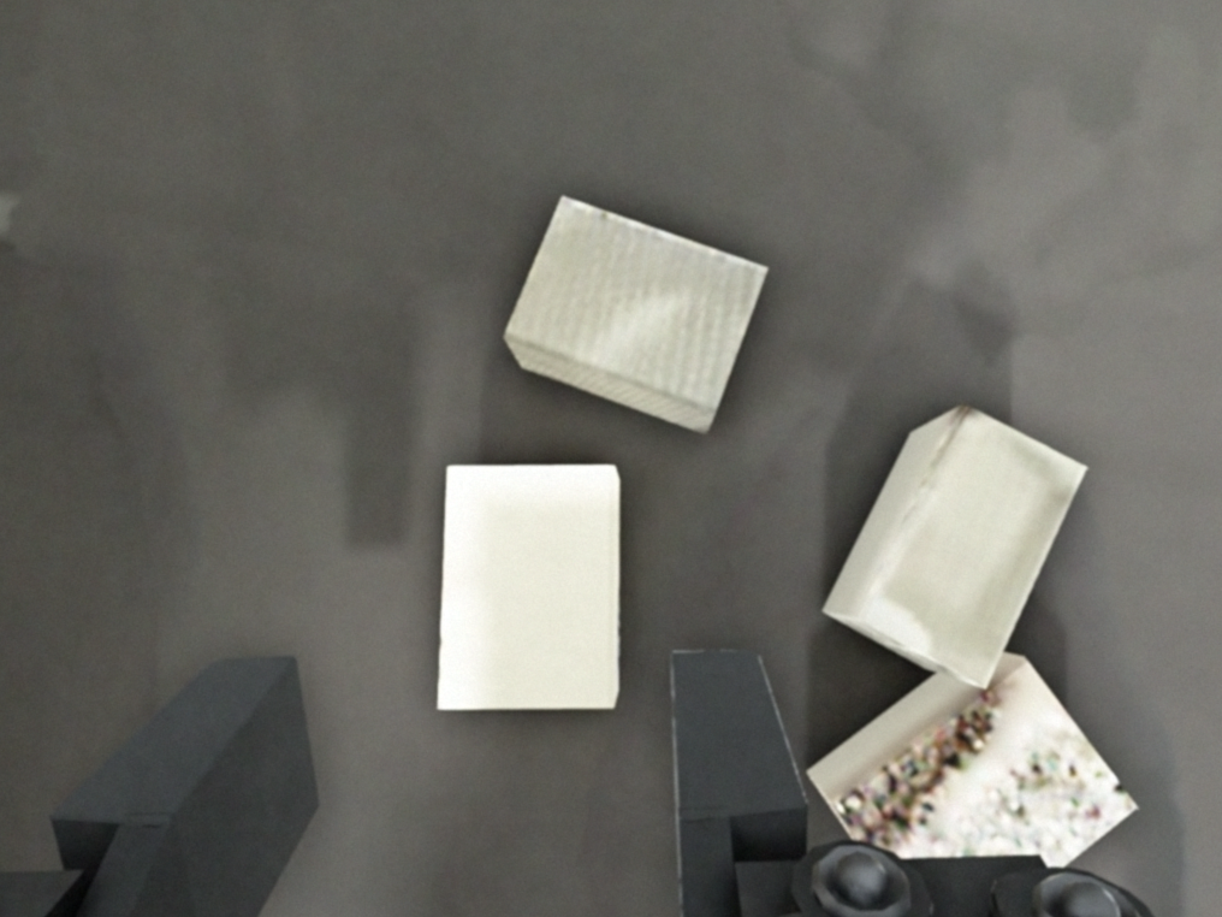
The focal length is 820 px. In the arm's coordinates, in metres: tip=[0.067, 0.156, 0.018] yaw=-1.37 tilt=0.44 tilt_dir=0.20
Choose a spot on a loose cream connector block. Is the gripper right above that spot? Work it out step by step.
Loose cream connector block: at (564, 567)
Spot straight below the gripper: (529, 694)
Offset right in the picture: about 0.005 m
Offset up in the picture: about 0.014 m
Picture right, in the arm's axes = (cos(yaw), sin(yaw)) = (cos(-1.37), sin(-1.37)) = (0.199, -0.980)
Picture up, in the arm's axes = (-sin(yaw), cos(yaw)) = (0.980, 0.199)
Move = offset right * picture right + offset up * picture up = 0.005 * (0.199, -0.980) + 0.014 * (0.980, 0.199) = (0.015, -0.002) m
Target = tip + move = (0.067, 0.156) + (0.015, -0.002) = (0.082, 0.154) m
Length of the move = sqrt(0.015^2 + (-0.002)^2) = 0.015 m
Lined up (within 0.02 m)? 0.015 < 0.02, so yes
